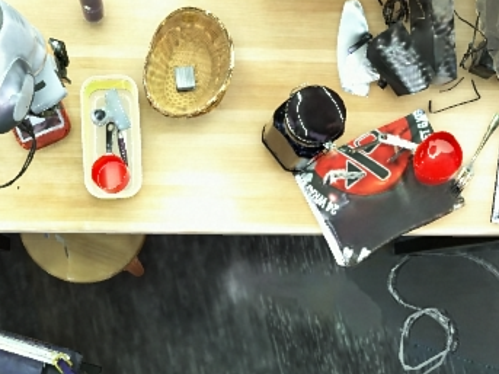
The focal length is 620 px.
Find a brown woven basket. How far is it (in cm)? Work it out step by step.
Position in the image: (214, 63)
Edges: (171, 116), (206, 10)
Span in pixels = sqrt((206 - 171)**2 + (116 - 10)**2) = 112 px
Real span ~ 22.1 cm
Depth = focal length * real span / span in pixels = 620 * 22.1 / 112 = 122.3 cm
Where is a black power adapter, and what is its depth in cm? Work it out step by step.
Position in the image: (397, 47)
Edges: (369, 44), (455, 40)
Span in pixels = sqrt((455 - 369)**2 + (44 - 40)**2) = 86 px
Real span ~ 18.5 cm
Depth = focal length * real span / span in pixels = 620 * 18.5 / 86 = 133.4 cm
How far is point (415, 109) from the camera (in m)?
1.313
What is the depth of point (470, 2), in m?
1.327
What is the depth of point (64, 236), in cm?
158.7
